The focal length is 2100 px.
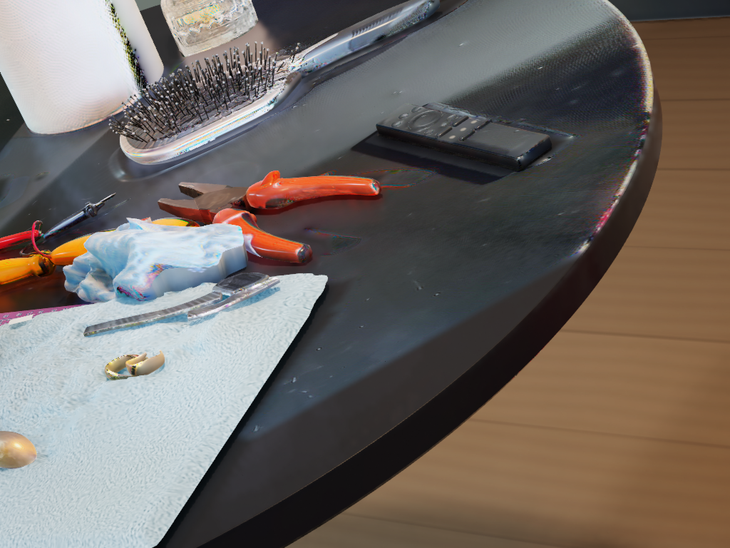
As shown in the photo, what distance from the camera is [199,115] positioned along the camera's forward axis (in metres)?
1.573

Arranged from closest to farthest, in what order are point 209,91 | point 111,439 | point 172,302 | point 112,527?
1. point 112,527
2. point 111,439
3. point 172,302
4. point 209,91

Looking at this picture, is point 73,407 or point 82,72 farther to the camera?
point 82,72

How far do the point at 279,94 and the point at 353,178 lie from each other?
201 mm

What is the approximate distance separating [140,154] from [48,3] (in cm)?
16.5

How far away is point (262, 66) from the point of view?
1.628 m

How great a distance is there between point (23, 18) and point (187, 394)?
0.527 meters

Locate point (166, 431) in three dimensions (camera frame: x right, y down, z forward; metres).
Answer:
(-0.115, 0.091, 1.215)

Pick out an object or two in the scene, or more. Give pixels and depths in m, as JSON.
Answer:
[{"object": "orange handled pliers", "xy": [236, 207], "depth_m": 1.445}, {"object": "silver wristwatch", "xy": [256, 285], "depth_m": 1.316}, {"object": "paddle hairbrush", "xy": [152, 132], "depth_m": 1.594}, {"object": "black remote control", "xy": [426, 123], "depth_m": 1.452}]

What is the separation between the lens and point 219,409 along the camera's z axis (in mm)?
1215

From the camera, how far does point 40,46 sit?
1672 mm

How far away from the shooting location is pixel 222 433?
1.195 m

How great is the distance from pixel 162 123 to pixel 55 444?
1.319 ft

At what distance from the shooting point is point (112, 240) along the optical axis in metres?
1.375

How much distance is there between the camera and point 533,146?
4.467 feet

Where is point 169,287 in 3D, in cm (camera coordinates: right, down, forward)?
(-12.8, 0.9, 136.9)

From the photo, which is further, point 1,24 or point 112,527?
point 1,24

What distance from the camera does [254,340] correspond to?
1273 millimetres
